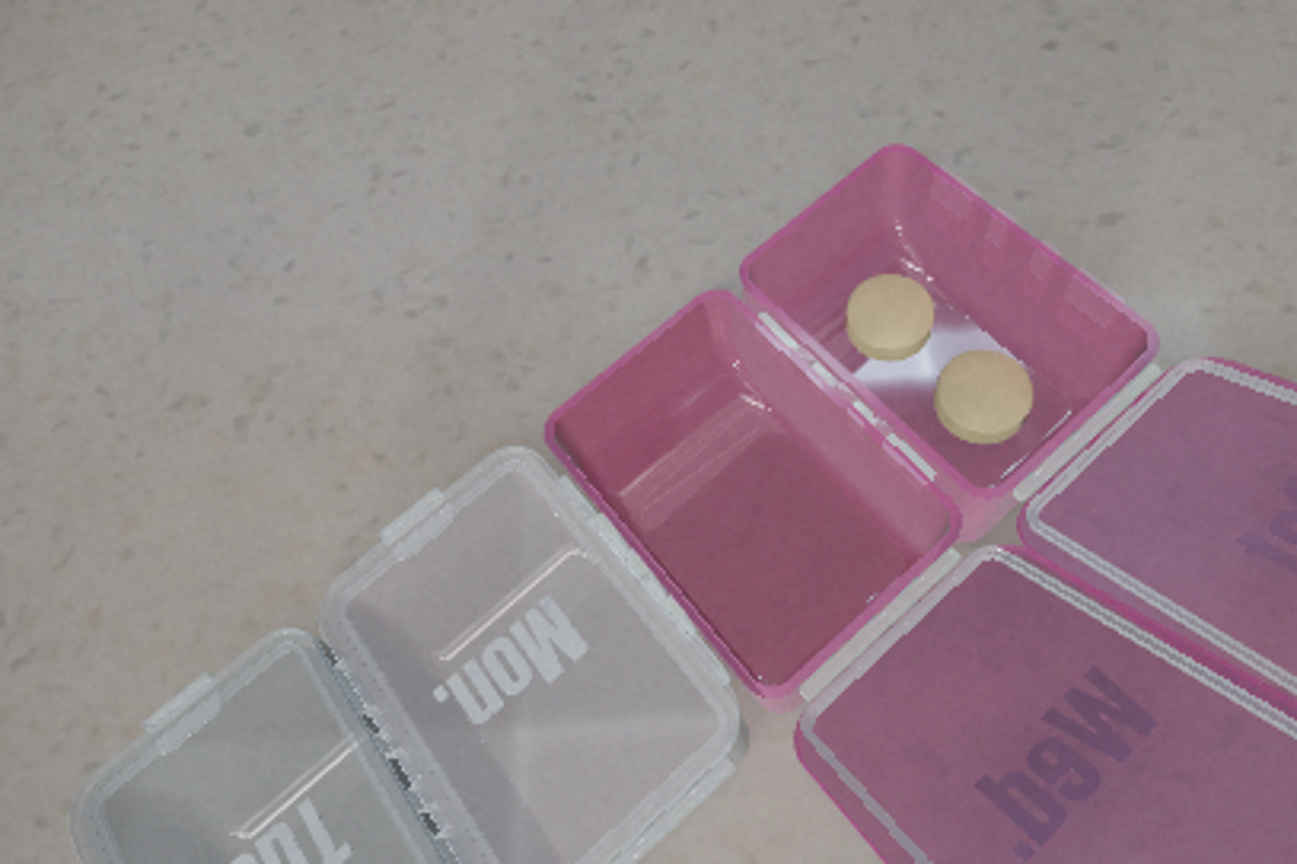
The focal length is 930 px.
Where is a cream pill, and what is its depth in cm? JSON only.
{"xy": [986, 384], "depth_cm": 10.9}
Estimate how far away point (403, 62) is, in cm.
16.3
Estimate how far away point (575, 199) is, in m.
0.144
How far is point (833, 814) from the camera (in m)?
0.101
